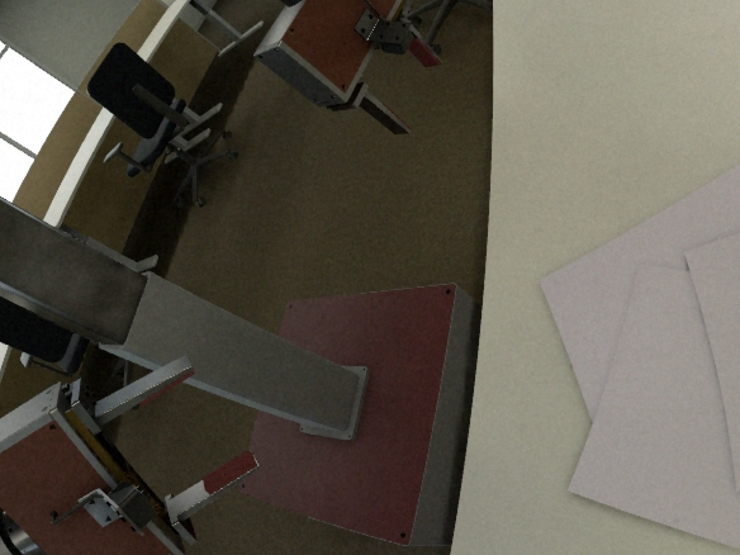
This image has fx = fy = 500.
Could you work out the distance between the pale lavender sheet at (669, 421) and pixel (662, 535)? (in mm) Return JSON.
=> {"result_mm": 91}
What distance is the pale lavender sheet at (669, 421) from the camera at? (in mm) Return JSON.
=> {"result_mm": 336}
distance camera pixel (280, 311)
(in mm) Return JSON.
=> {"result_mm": 1998}
Which lies at the greater depth: pixel (378, 325) or pixel (441, 387)? Return JSON.
=> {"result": "pixel (378, 325)"}
